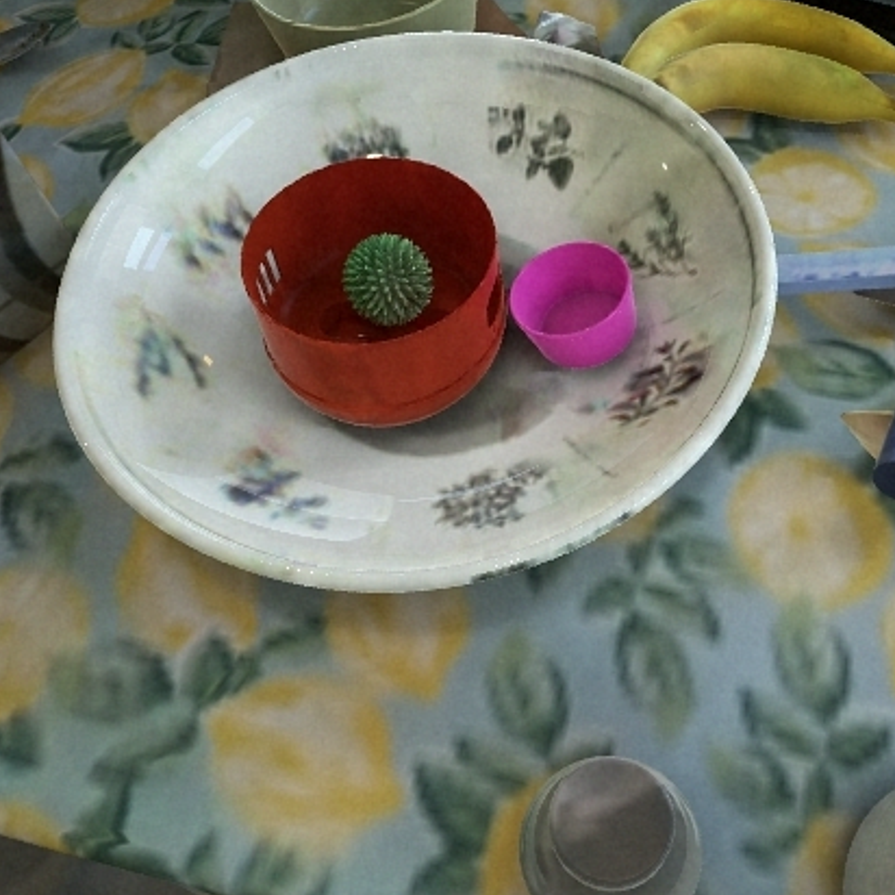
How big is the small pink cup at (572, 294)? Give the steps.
True size ~ 6.5 cm
Edges: (538, 255), (621, 351)
Apparent size = sqrt((621 - 538)**2 + (351 - 255)**2) = 127 px
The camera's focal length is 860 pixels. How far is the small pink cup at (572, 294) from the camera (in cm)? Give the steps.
Distance from the camera = focal length * true size / apparent size = 860 * 6.5 / 127 = 44.0 cm
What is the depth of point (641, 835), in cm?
24.6
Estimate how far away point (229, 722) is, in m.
0.372
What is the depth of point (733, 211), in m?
0.409
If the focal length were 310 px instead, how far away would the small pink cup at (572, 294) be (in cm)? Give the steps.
Distance from the camera = focal length * true size / apparent size = 310 * 6.5 / 127 = 15.9 cm
